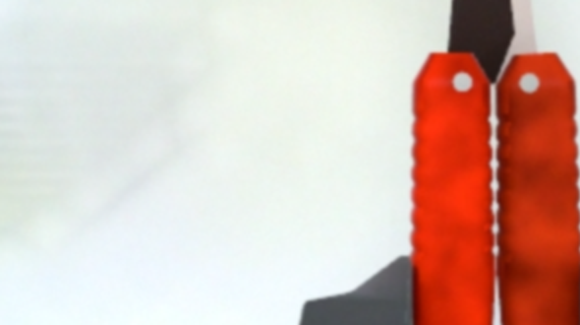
(1) Out of the surface at x=562, y=218 and the surface at x=271, y=94, which is closer in?
Solution: The surface at x=562, y=218
(2) camera to the red thread scissors seen at x=513, y=70 distance pls
Round it.
Solution: 18 cm
(3) What is the depth value of the surface at x=149, y=208? Round it.
Solution: 26 cm
(4) Give me the depth of the surface at x=86, y=234. Round it.
Solution: 26 cm
